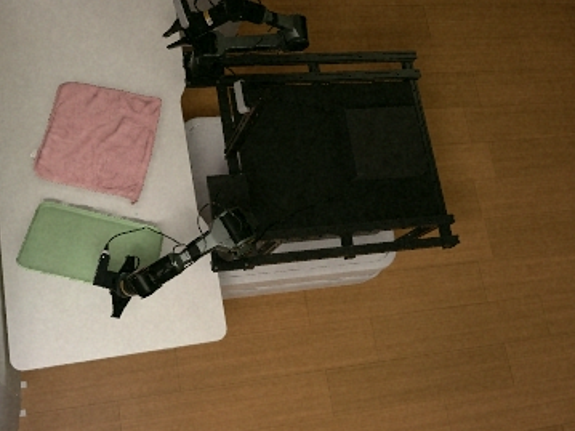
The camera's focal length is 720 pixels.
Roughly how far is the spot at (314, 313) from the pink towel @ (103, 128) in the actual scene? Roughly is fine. 4 feet
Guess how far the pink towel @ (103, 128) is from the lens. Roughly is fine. 7 feet
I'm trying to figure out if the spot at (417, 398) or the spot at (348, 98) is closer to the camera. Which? the spot at (348, 98)
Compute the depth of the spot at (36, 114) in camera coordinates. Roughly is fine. 7 feet
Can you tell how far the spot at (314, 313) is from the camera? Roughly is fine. 10 feet
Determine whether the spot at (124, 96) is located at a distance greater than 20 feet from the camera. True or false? false
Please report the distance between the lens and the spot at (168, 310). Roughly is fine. 7 feet
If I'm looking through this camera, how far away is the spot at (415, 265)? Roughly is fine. 11 feet
